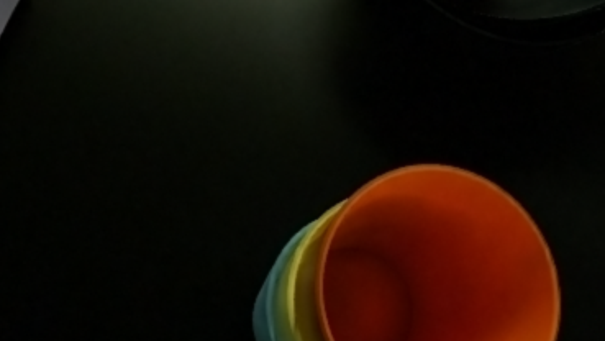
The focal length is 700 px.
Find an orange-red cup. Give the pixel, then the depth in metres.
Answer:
[423, 264], 0.276 metres

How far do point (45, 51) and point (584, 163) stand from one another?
303 mm

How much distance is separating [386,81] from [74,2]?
0.17 metres

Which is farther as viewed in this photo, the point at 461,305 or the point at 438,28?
the point at 438,28

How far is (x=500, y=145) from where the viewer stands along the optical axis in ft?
1.32

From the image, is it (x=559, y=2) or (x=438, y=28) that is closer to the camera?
(x=438, y=28)

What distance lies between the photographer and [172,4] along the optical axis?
1.221 feet

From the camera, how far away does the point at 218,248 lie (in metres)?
0.34

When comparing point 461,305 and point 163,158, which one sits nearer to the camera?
point 461,305

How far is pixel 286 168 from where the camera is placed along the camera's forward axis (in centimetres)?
36.5

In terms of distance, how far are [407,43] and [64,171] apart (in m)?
0.20

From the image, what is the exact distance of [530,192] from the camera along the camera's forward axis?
15.73 inches

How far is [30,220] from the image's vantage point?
32.4 cm

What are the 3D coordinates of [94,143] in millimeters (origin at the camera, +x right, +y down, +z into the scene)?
(-103, -13, 342)

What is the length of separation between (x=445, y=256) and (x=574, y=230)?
17.0 cm

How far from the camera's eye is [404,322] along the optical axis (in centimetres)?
28.6

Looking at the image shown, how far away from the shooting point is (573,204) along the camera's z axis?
405mm

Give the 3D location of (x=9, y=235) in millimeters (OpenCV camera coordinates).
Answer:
(-137, 30, 320)
